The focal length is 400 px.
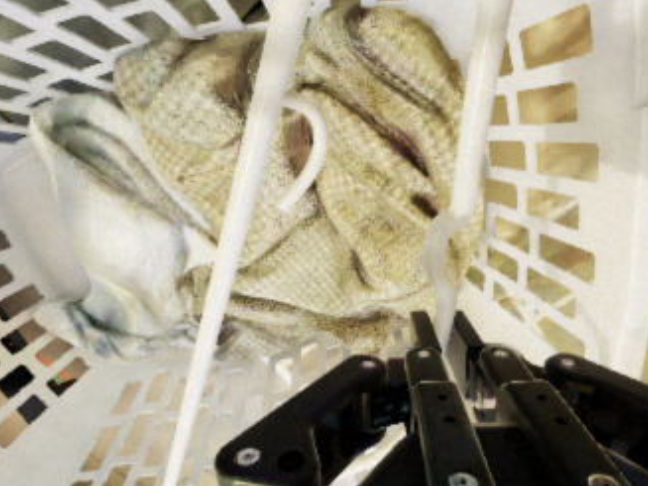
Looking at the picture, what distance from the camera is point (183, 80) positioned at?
12.23 inches

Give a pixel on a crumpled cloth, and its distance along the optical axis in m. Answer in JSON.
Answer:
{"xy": [96, 201], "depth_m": 0.379}

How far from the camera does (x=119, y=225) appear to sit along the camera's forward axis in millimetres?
382

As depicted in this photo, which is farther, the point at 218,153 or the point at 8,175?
the point at 8,175

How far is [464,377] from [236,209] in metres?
0.096

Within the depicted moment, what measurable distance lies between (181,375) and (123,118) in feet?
0.978

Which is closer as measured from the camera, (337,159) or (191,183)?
(337,159)

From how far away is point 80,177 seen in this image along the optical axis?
1.249 ft

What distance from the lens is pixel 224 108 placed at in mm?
321

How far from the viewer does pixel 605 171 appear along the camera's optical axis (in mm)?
217

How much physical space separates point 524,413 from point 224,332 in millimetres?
445

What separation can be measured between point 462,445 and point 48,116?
0.420 metres

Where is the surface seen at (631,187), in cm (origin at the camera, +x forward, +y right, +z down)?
(20.1, 16.1, -2.5)

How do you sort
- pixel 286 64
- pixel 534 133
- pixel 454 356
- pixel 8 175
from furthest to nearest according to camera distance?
pixel 8 175, pixel 534 133, pixel 454 356, pixel 286 64

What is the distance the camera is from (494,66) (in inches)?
3.85

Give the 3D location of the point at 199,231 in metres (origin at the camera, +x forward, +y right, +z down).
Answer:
(0.408, -0.116, -0.001)

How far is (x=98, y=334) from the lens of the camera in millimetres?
466

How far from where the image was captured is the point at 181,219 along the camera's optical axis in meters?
0.401
